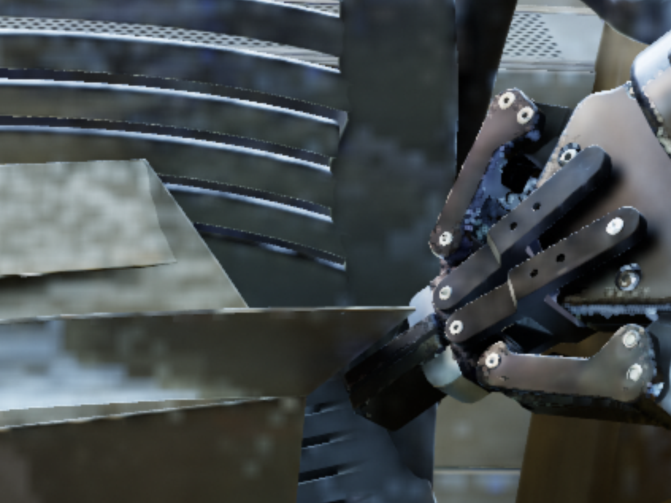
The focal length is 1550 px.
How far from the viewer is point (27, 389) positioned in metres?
0.486

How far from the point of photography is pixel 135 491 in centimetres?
54.2

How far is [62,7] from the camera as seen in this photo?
71.4 centimetres

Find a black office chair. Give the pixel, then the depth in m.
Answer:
[411, 124], 0.693 m

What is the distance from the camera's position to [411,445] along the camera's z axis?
0.721 metres

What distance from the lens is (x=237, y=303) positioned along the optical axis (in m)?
0.609

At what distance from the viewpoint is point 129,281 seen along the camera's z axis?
2.041ft

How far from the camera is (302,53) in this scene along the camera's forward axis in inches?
31.02

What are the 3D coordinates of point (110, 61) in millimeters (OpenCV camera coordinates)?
(-105, -89, 723)

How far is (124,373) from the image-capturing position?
1.591 feet

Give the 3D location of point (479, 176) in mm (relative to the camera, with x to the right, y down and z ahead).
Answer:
(45, -23, 484)

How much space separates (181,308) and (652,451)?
0.293 m

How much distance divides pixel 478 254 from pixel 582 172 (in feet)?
0.136
